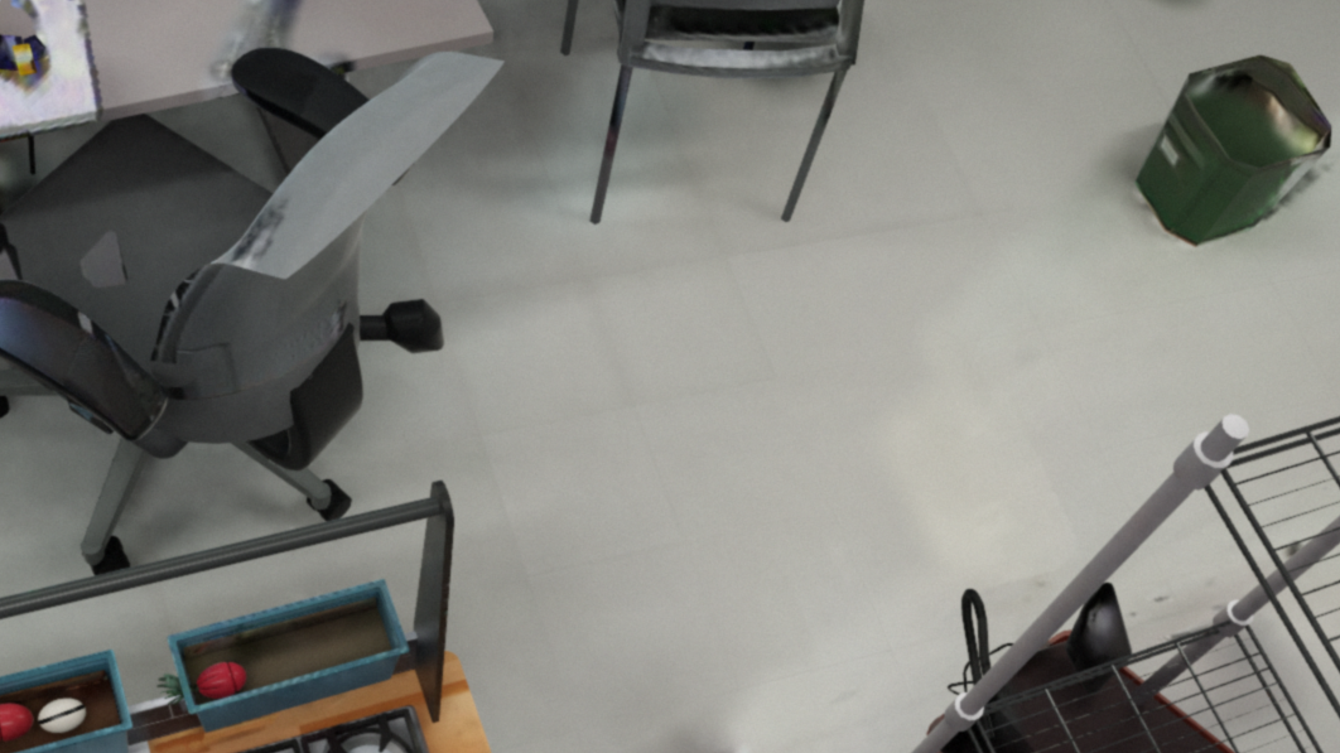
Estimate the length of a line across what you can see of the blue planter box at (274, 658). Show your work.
Real size ≈ 25.9 cm
Opposite edges: (180, 686), (399, 622)
Apparent size = √((399 - 180)² + (686 - 622)²) = 228 px
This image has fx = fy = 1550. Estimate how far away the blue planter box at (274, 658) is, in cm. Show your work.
Distance from the camera = focal length × real size / apparent size = 1550 × 25.9 / 228 = 176.1 cm
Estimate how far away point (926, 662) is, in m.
2.828
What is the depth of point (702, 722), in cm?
268.9
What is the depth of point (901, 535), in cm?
294.0
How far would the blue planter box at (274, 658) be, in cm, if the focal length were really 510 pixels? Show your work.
Distance from the camera = focal length × real size / apparent size = 510 × 25.9 / 228 = 57.9 cm
